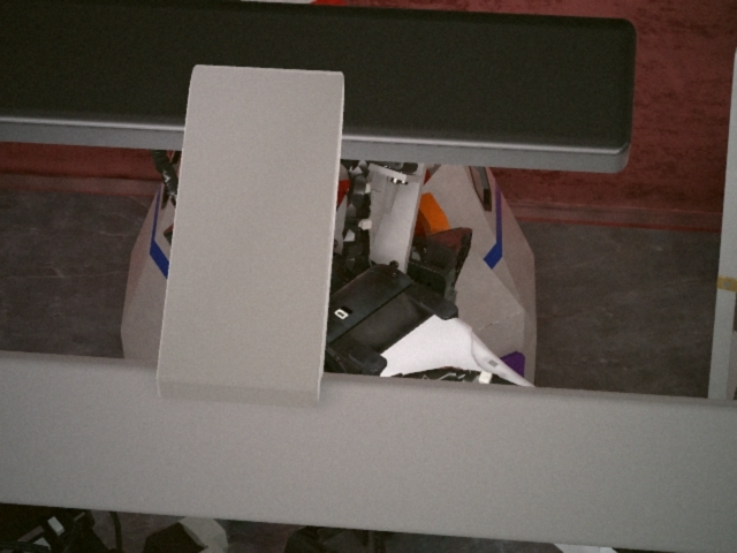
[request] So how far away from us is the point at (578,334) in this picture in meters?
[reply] Looks like 1.72 metres.
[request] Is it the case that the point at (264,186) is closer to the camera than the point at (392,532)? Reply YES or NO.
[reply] YES
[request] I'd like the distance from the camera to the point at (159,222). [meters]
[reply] Maybe 1.56 metres.
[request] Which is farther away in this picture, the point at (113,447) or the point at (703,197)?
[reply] The farther one is the point at (703,197).
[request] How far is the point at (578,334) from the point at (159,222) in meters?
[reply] It comes to 0.35 metres.
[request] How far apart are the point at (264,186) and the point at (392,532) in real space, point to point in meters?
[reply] Approximately 1.06 metres.
